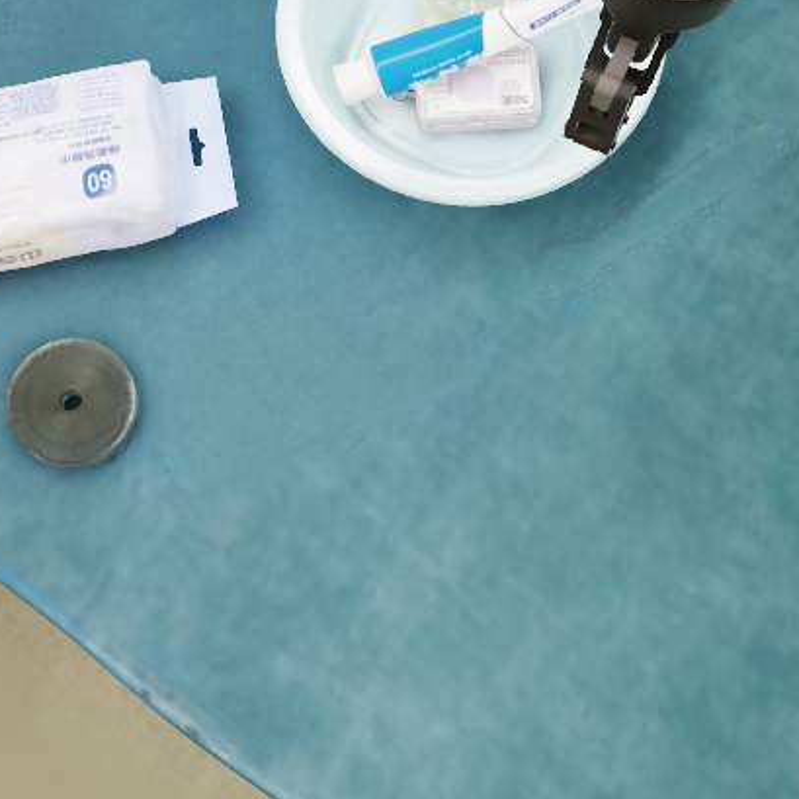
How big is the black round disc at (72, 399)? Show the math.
Real size ≈ 8.9 cm
Endpoints: (72, 338), (72, 466)
Size in the image = 466 - 338 = 128 px
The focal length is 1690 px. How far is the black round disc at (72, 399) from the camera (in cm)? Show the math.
Distance = focal length · real size / size in the image = 1690 · 8.9 / 128 = 117.5 cm
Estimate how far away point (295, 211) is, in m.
1.20
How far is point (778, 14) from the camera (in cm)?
121.8
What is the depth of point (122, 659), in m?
1.12
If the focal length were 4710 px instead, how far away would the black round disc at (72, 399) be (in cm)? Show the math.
Distance = focal length · real size / size in the image = 4710 · 8.9 / 128 = 327.5 cm
